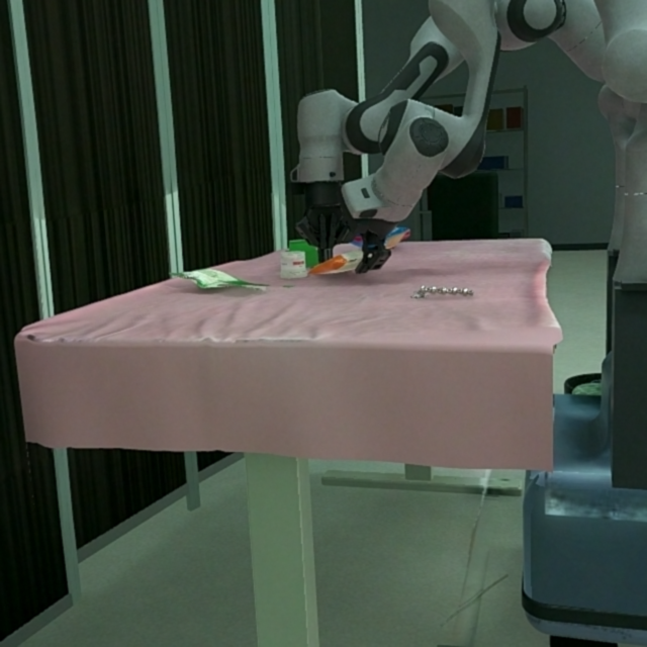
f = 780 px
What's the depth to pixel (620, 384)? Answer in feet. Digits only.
4.1

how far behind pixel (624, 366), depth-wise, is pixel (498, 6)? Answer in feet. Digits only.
1.1

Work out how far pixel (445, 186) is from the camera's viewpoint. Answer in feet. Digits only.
9.6

